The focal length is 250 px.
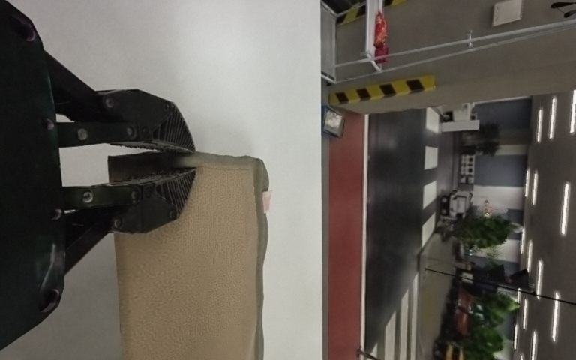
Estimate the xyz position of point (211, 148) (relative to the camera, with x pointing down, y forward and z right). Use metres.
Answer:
(-0.043, 0.349, -0.106)

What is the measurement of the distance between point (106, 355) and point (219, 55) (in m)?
0.378

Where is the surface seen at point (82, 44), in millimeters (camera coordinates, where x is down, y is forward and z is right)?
(-125, 235, -191)

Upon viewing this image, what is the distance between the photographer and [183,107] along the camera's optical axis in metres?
0.315

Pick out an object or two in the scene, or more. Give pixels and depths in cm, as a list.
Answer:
- snack bag [380, 23]: 167.7 cm

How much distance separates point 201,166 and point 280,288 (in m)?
0.356

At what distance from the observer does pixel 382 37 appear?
1.697m

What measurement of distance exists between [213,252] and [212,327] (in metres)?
0.070

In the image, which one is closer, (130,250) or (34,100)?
(34,100)

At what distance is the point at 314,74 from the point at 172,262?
0.474 metres

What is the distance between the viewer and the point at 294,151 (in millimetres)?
498

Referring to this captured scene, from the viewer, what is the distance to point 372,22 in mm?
1671

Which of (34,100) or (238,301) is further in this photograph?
(238,301)

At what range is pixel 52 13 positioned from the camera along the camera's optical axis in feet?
0.715

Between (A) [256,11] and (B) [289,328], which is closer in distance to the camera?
(A) [256,11]

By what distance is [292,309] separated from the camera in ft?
1.701

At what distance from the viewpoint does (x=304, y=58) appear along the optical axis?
1.666 feet

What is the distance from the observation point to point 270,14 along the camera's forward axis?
0.427 m
